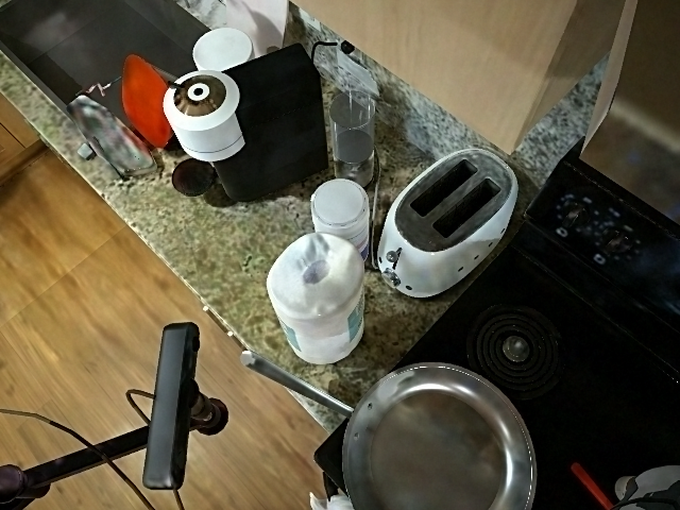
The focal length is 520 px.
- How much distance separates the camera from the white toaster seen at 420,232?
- ~928 mm
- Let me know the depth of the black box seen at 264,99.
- ~937 mm
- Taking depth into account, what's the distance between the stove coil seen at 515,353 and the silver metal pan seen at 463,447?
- ~197 mm
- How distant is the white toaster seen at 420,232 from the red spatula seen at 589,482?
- ~501 mm
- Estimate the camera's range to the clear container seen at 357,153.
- ~1046 mm
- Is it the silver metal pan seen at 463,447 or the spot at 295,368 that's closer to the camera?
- the silver metal pan seen at 463,447
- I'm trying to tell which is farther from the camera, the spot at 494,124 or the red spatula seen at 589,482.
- the red spatula seen at 589,482
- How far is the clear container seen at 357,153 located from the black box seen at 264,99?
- ~216 mm
